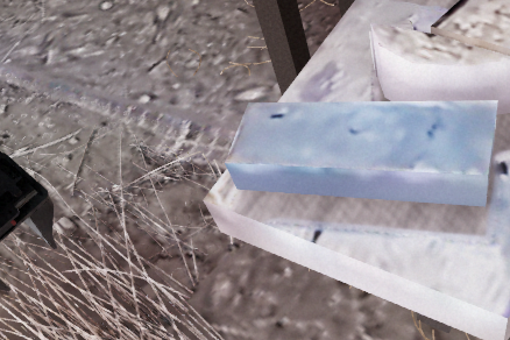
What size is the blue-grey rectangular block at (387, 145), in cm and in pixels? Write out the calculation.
Physical span: about 13.3 cm
Edge pixels: (235, 135), (492, 153)
Span in pixels = sqrt((492 - 235)^2 + (153 - 135)^2) = 258 px
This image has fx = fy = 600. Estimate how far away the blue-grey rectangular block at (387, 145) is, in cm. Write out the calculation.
Distance = focal length * physical span / span in pixels = 600 * 13.3 / 258 = 30.9 cm
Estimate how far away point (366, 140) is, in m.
0.298
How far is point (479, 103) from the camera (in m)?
0.295
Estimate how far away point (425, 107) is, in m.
0.301
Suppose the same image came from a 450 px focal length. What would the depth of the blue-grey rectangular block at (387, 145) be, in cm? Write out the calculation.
Distance = focal length * physical span / span in pixels = 450 * 13.3 / 258 = 23.2 cm
